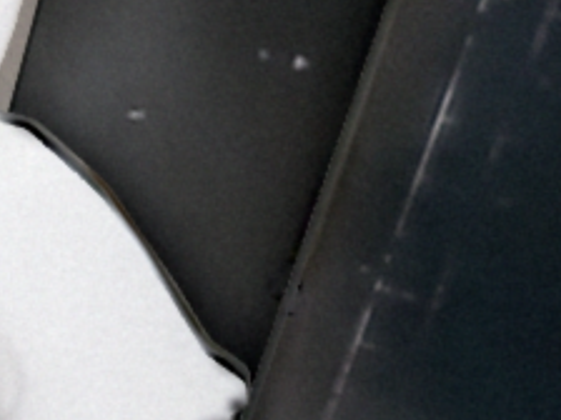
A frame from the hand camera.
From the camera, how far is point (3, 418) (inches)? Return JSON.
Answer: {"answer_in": 7.1}
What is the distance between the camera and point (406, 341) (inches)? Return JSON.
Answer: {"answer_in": 7.0}
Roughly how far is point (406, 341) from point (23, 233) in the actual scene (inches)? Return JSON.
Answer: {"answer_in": 2.6}
